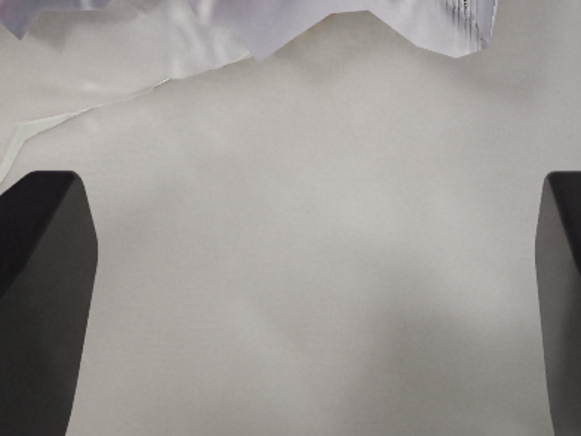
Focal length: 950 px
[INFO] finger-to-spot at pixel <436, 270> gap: 10.2 cm
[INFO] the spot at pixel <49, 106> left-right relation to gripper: Left
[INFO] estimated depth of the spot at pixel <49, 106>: 17.9 cm
